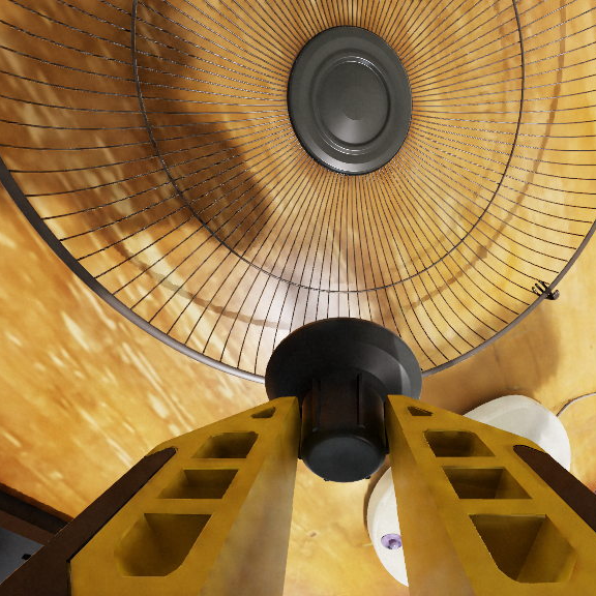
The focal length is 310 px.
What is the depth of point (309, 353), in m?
0.10
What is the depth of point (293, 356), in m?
0.10
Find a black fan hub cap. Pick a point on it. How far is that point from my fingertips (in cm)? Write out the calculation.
Where the fingertips would meet: pixel (342, 410), depth: about 9.4 cm
Black fan hub cap: pixel (334, 445), depth: about 8.6 cm
Ahead = object depth - fingertip depth = 8.6 - 9.4 = -0.8 cm
Right of the fingertips: about -0.2 cm
Down from the fingertips: about 0.7 cm
Total distance = sqrt(ahead^2 + right^2 + down^2) = sqrt((-0.8)^2 + (-0.2)^2 + 0.7^2) = 1.1 cm
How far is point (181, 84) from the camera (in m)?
0.22
